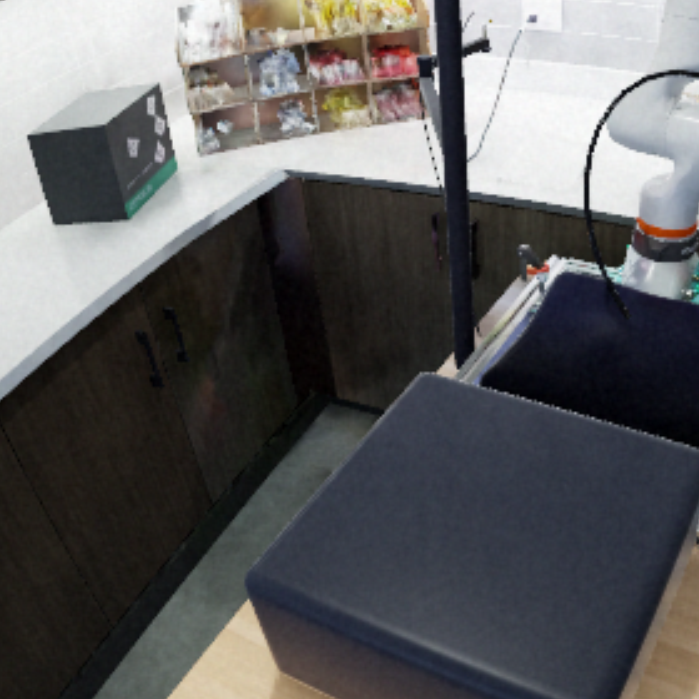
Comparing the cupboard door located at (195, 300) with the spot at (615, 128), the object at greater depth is the cupboard door located at (195, 300).
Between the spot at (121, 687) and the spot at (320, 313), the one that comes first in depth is the spot at (121, 687).
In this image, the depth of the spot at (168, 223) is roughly 1.9 m.
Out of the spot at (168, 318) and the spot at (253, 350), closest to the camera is the spot at (168, 318).
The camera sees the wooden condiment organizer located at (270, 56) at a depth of 2.1 m.
